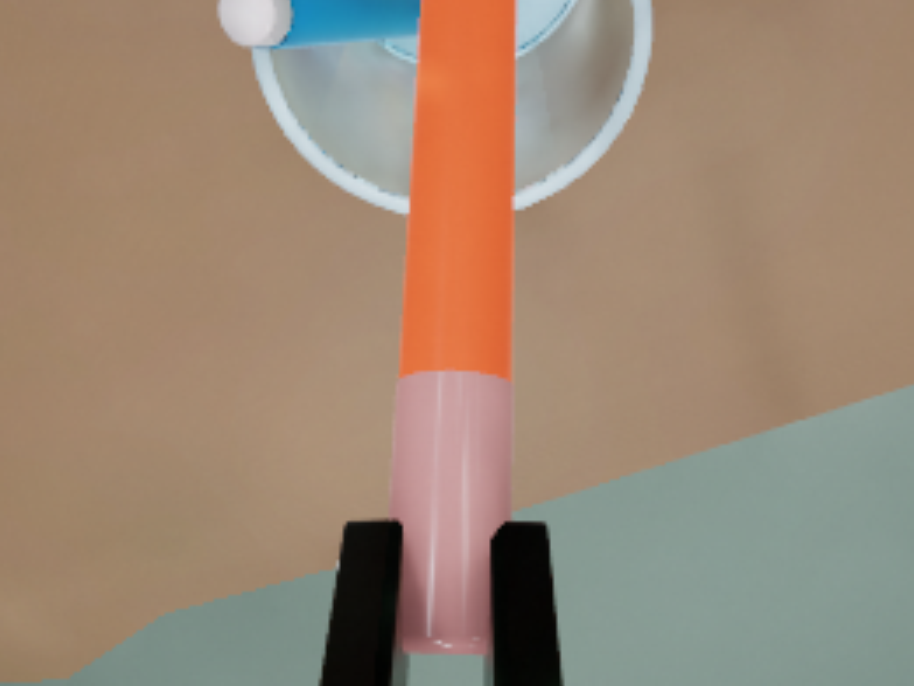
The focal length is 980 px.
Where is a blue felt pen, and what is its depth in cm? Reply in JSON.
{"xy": [260, 19], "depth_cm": 19.0}
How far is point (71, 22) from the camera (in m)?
0.312
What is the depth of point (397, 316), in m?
0.374
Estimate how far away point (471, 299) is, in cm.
12.1
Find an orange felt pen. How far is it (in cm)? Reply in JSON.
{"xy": [442, 558], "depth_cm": 11.0}
